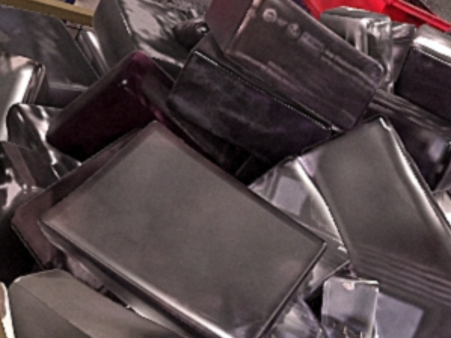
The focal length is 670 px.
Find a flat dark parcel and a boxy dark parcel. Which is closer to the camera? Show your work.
Flat dark parcel: at (193, 279), depth ≈ 79.1 cm
Boxy dark parcel: at (249, 26), depth ≈ 87.3 cm
Compare the depths: 79.1 < 87.3
Closer to the camera: flat dark parcel
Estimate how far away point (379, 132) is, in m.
0.94
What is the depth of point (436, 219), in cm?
91.1
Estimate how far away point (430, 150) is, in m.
1.12
